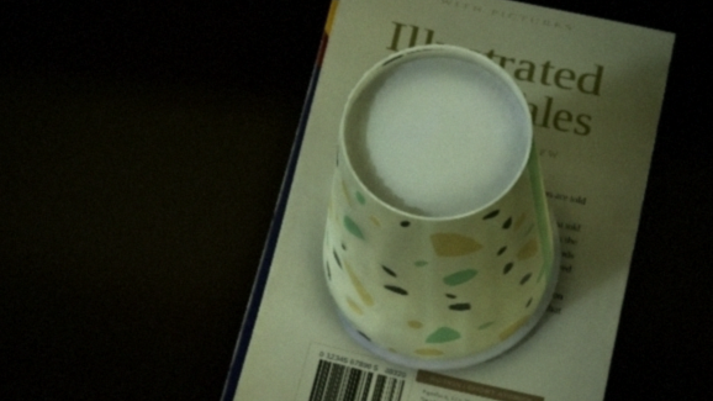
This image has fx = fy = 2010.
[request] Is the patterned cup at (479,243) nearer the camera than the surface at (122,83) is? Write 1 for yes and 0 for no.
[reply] 1
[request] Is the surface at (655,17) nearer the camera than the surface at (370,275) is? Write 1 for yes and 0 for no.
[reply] 0
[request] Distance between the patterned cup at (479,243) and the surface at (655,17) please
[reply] Around 0.215m.
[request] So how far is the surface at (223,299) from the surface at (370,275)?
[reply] Straight line: 0.130m.
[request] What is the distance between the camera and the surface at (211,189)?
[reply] 0.796m from the camera.
